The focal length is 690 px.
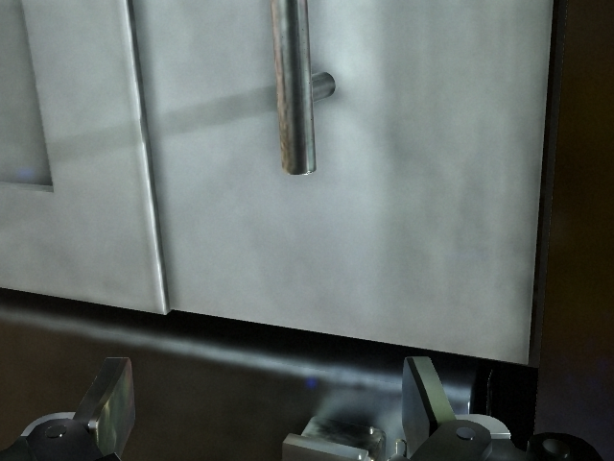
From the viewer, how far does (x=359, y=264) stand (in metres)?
0.280

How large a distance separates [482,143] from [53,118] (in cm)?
19.4

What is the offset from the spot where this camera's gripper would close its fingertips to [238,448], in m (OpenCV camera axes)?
(-0.022, 0.064, 0.125)

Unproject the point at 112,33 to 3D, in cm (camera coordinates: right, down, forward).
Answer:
(-8.2, -8.3, 28.9)

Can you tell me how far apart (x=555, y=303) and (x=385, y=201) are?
72mm

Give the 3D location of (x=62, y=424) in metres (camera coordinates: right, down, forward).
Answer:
(-0.056, 0.044, 0.157)

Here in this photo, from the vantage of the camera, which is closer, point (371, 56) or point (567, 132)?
point (567, 132)

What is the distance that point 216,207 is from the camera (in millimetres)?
298

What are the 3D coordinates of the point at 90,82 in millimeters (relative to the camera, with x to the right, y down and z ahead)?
(-95, -65, 302)

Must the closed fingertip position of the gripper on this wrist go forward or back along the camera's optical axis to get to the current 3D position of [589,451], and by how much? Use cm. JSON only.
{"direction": "back", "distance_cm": 6.3}

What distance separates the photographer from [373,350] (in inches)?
12.42

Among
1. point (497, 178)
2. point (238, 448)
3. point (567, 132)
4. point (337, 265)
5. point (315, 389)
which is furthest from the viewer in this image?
point (238, 448)

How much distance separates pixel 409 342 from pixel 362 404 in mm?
38

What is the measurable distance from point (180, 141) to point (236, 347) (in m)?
0.100

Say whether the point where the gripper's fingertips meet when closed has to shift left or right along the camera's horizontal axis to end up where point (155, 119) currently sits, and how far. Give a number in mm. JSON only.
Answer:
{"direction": "left", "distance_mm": 54}

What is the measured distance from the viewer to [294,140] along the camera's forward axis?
0.768ft

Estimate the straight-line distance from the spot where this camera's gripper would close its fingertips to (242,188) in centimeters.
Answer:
10.1

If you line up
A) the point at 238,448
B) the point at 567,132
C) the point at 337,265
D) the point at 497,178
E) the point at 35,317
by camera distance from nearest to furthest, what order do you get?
the point at 567,132 → the point at 497,178 → the point at 337,265 → the point at 238,448 → the point at 35,317

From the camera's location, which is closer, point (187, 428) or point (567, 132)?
point (567, 132)

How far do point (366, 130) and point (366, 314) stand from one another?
0.253 ft

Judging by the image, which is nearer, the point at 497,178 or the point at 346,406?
the point at 497,178

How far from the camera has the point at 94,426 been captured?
161mm

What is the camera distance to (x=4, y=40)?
1.062 ft

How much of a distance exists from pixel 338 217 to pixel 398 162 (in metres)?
0.034

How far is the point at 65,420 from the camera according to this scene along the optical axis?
6.26 inches

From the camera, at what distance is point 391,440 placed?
0.298 m

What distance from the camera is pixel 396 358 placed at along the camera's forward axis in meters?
0.307
